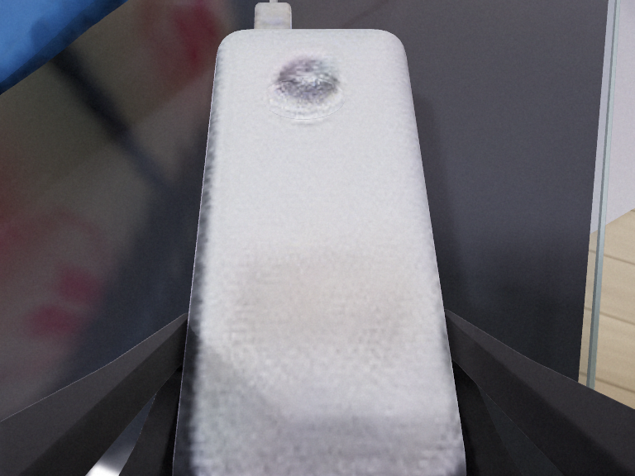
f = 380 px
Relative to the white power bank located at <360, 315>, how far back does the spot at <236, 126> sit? 2.3cm.
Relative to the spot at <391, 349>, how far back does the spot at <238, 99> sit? 3.0cm.
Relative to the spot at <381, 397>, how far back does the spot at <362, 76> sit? 4.0cm.
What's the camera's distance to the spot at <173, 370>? 9.3cm.
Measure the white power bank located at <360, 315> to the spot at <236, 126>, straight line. 7.2cm.
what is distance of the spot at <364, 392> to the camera 9.4cm.
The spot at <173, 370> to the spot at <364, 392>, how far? 4.7cm.
